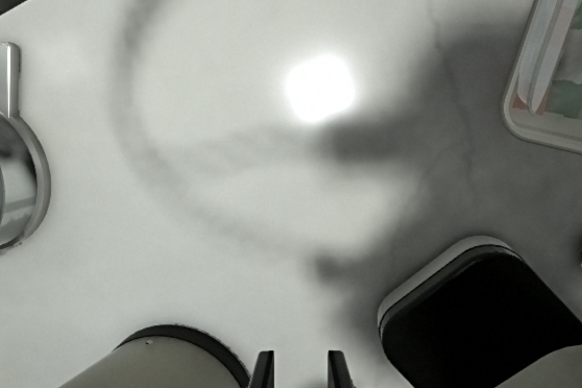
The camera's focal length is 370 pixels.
The arm brings its fingertips to the spot at (103,241) by translating the gripper 210 millimetres to the left, 33 millimetres up and 238 millimetres forward.
The scene depth at the spot at (163,81) is 352 millimetres.
Per the wrist feed, pointing the jaws at the spot at (248,69) needs a move up.
In this image, the spot at (248,69) sits on the gripper's left.
